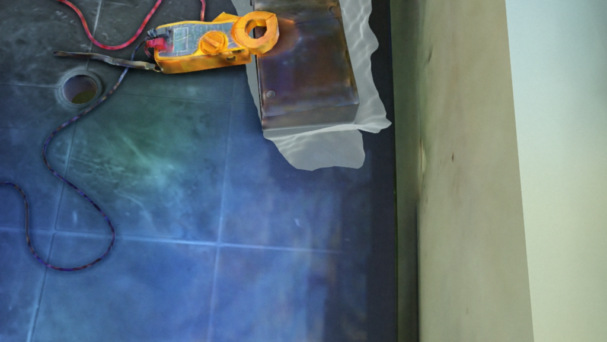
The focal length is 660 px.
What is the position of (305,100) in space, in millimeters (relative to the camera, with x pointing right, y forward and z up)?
(2, 755, 81)

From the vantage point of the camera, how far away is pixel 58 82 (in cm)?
79.7

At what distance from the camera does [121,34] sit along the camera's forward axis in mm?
832

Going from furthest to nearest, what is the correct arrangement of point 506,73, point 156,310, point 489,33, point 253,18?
point 253,18, point 156,310, point 489,33, point 506,73

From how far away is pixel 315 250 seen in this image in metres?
0.735

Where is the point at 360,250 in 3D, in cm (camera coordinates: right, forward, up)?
(6.4, 73.9, -8.9)

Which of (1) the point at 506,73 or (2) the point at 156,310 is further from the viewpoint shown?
(2) the point at 156,310

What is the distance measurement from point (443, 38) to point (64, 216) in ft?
1.517

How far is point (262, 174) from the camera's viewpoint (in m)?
0.768

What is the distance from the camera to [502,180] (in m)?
0.502

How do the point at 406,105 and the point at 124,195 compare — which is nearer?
the point at 124,195

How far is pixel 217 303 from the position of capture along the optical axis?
703 millimetres

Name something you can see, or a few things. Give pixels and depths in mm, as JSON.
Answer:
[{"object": "yellow clamp meter", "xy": [188, 44], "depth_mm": 790}]

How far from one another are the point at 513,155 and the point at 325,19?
384mm

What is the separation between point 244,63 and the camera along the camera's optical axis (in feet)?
2.625

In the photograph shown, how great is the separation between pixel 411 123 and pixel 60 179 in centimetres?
43.7

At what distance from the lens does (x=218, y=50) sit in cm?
77.8

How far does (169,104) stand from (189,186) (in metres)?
0.112
